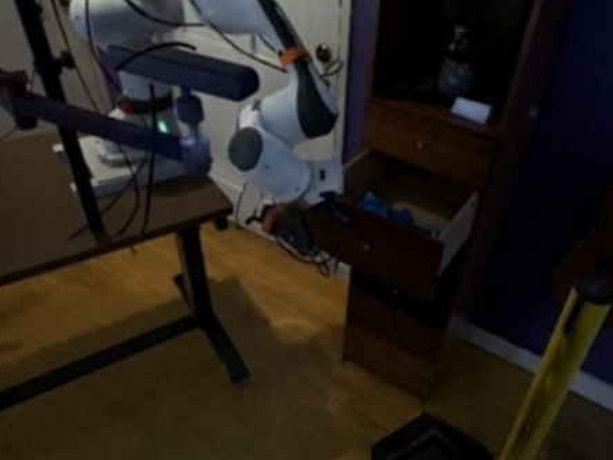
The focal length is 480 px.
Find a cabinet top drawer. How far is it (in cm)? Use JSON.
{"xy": [476, 158], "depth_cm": 113.4}
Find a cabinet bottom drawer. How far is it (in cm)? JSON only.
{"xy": [360, 350], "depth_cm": 175.5}
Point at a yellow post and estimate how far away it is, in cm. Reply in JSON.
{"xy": [594, 294], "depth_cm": 83.9}
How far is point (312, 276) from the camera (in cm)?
225.3
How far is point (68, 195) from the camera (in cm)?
118.9
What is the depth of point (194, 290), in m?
1.636
